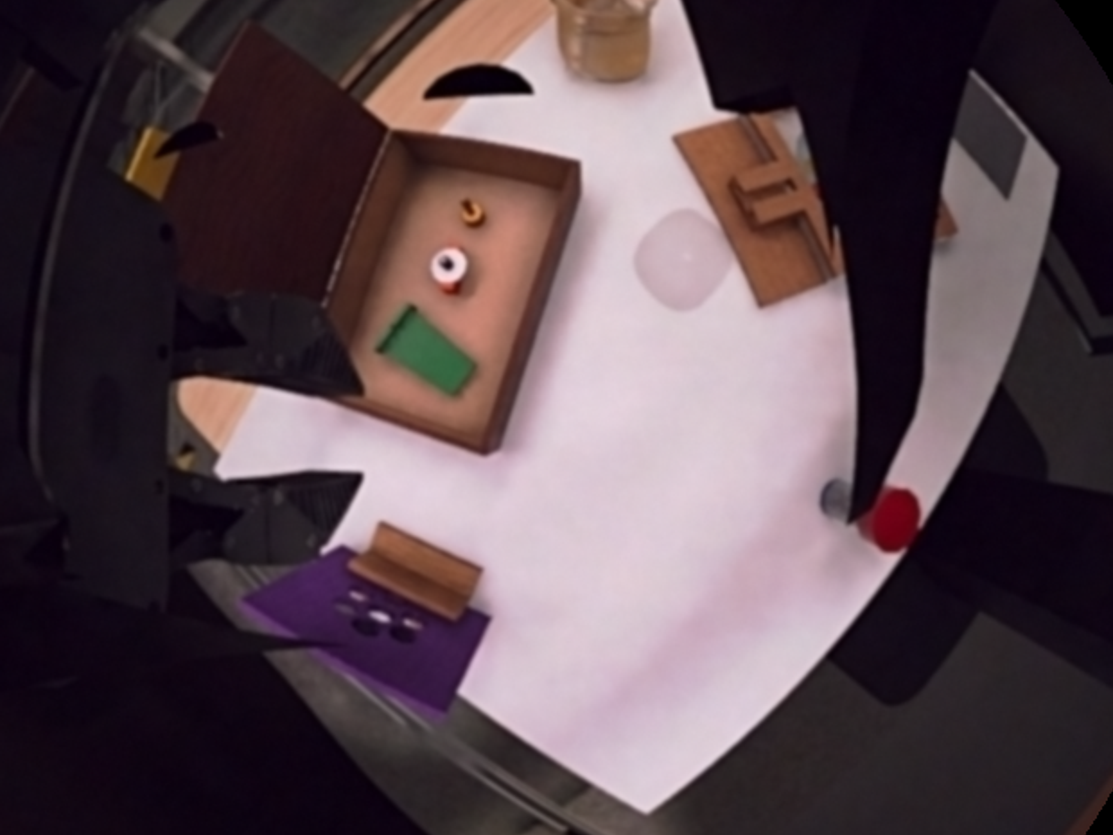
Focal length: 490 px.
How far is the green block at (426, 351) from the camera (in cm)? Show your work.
True span ≈ 6.4 cm
Endpoints: (390, 325), (466, 380)
Span in the image = √((466 − 390)² + (380 − 325)²) = 94 px
Depth = focal length × true span ÷ span in the image = 490 × 6.4 ÷ 94 = 33.4 cm
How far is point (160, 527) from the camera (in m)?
0.073
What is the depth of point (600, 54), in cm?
27.4
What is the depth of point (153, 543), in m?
0.071
